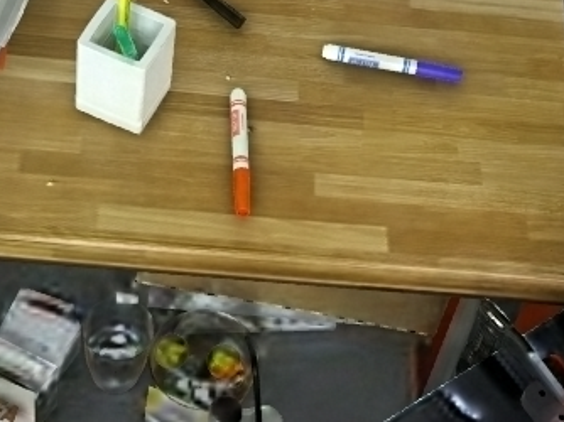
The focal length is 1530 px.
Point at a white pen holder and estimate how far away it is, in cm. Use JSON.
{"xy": [132, 83], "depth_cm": 136.3}
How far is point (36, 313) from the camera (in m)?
1.893
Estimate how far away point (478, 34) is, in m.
1.544
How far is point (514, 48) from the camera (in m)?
1.538
